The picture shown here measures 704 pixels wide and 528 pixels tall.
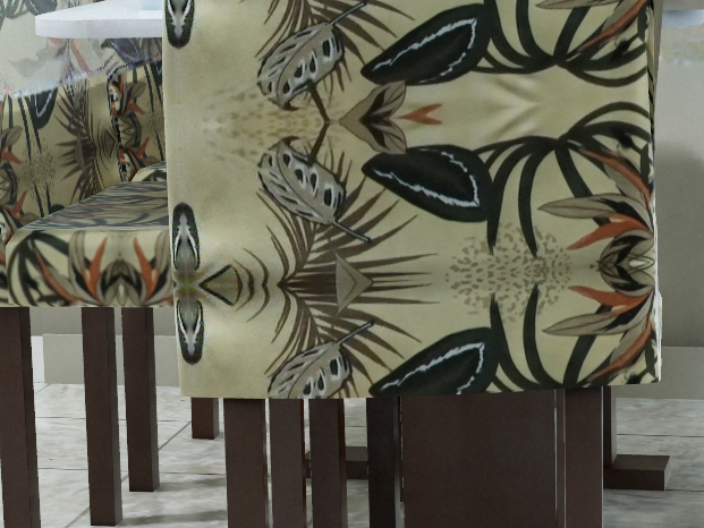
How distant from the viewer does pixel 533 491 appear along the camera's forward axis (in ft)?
9.913

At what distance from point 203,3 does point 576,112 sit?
14.53 inches

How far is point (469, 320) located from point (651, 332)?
7.03 inches

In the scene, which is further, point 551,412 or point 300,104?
point 551,412

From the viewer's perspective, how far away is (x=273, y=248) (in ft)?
7.446

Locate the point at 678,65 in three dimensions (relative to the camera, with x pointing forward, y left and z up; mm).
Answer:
(3989, -556, 339)

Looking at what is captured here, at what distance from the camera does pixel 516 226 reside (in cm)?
224.9

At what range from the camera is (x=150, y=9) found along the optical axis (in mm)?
2835

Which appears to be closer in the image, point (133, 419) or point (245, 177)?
point (245, 177)

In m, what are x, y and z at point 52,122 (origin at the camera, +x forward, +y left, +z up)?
(3.098, 0.396, 0.187)

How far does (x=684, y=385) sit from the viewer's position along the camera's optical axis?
4.073m

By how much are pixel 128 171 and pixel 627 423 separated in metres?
1.016

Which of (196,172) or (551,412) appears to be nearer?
(196,172)

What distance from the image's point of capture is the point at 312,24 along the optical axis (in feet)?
7.262

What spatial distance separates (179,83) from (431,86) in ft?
0.795

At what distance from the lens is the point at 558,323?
89.43 inches

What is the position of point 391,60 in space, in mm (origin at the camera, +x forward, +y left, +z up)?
(2218, -38, 193)

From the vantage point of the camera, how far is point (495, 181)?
2.240 m

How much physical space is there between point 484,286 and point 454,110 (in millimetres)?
174

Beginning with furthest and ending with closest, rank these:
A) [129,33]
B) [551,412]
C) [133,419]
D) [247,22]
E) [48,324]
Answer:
[48,324]
[133,419]
[551,412]
[129,33]
[247,22]

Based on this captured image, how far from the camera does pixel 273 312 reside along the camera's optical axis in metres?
2.286

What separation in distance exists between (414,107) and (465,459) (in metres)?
0.907

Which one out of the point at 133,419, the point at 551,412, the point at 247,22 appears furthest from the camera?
the point at 133,419
